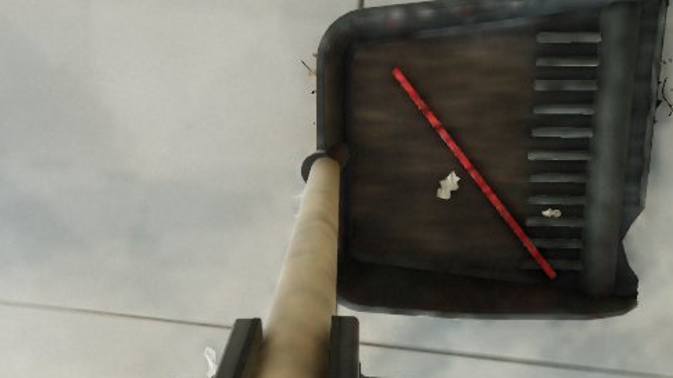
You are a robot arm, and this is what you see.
Q: Out of pixel (x=96, y=218) and the dark grey dustpan near (x=579, y=134), which one is the farther away?
A: pixel (x=96, y=218)
Q: Out of the red straw near (x=535, y=254) and pixel (x=69, y=286), which one is the farther away?
A: pixel (x=69, y=286)
Q: What's the distance to pixel (x=20, y=31) from the camera position in millimeters? Leave out the unit.
A: 545
Q: Is pixel (x=4, y=275) more distant from the camera than 300mm?
A: Yes
Q: Pixel (x=122, y=94) is how far from the camera in millimeters? Leave out the unit.
A: 551
